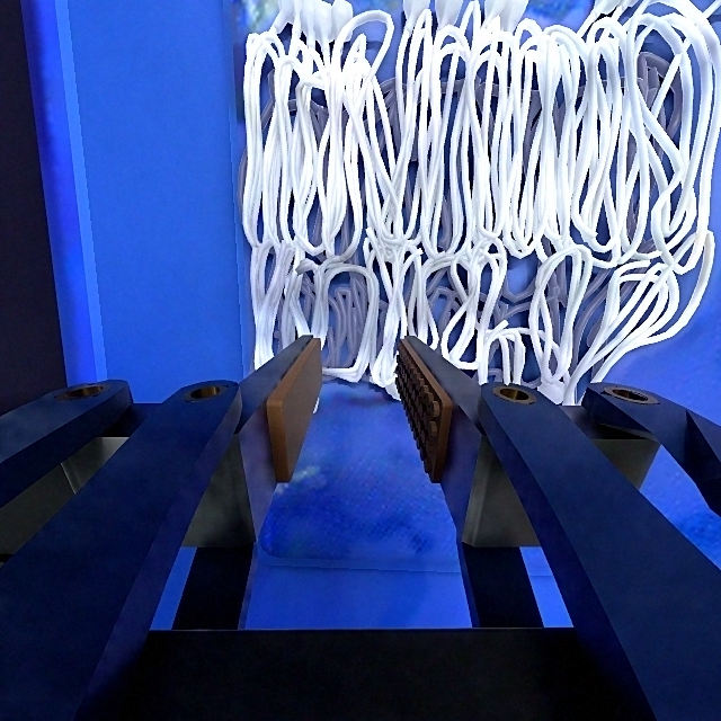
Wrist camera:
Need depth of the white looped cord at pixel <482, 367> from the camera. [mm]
153 mm
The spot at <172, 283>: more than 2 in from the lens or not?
yes
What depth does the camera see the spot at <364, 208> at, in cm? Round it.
16 cm
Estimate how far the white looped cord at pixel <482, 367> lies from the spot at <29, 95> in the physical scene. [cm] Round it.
32 cm
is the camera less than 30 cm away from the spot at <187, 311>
yes
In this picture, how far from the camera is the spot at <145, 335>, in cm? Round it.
11 cm
